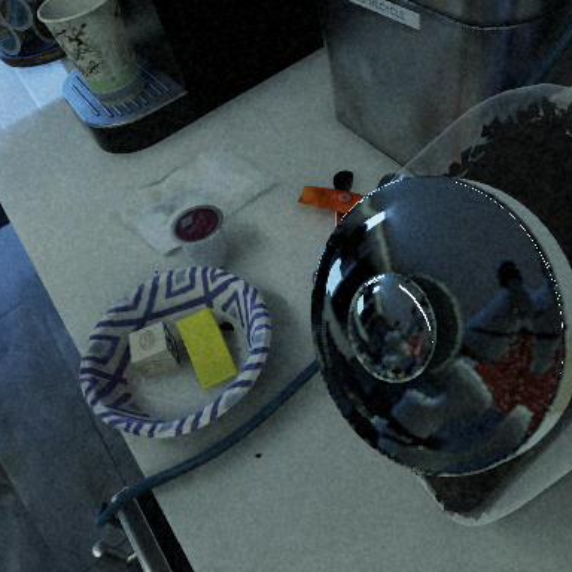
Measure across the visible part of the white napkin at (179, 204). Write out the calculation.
Physical size ≈ 14.0 cm
Opposite edges: (136, 232), (246, 162)
Apparent size = √((246 - 136)² + (232 - 162)²) = 130 px
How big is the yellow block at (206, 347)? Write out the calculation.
Physical size ≈ 6.1 cm
Opposite edges: (193, 314), (221, 382)
Apparent size = √((221 - 193)² + (382 - 314)²) = 74 px
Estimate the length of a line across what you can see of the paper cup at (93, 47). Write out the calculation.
Physical size ≈ 7.1 cm
Opposite edges: (73, 62), (125, 25)
Apparent size = √((125 - 73)² + (62 - 25)²) = 64 px
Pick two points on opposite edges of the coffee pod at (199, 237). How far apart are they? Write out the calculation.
Physical size ≈ 4.4 cm
Opposite edges: (176, 242), (224, 233)
Apparent size = √((224 - 176)² + (242 - 233)²) = 49 px
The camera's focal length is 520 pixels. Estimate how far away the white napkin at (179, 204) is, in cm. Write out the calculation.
Depth = focal length × physical size / apparent size = 520 × 14.0 / 130 = 56.0 cm
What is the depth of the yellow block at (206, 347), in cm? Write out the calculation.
Depth = focal length × physical size / apparent size = 520 × 6.1 / 74 = 42.9 cm
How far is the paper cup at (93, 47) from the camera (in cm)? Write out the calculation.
Depth = focal length × physical size / apparent size = 520 × 7.1 / 64 = 57.7 cm
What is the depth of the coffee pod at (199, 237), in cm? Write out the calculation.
Depth = focal length × physical size / apparent size = 520 × 4.4 / 49 = 46.7 cm
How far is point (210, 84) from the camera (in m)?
0.629
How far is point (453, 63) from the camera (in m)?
0.375
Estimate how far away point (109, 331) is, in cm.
42.9
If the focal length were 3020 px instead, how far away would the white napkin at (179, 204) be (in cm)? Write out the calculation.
Depth = focal length × physical size / apparent size = 3020 × 14.0 / 130 = 325.2 cm
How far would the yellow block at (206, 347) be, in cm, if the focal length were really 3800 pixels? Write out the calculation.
Depth = focal length × physical size / apparent size = 3800 × 6.1 / 74 = 313.2 cm
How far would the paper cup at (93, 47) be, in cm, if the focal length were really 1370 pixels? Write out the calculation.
Depth = focal length × physical size / apparent size = 1370 × 7.1 / 64 = 152.0 cm
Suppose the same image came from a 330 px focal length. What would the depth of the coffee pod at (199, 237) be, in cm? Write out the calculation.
Depth = focal length × physical size / apparent size = 330 × 4.4 / 49 = 29.6 cm
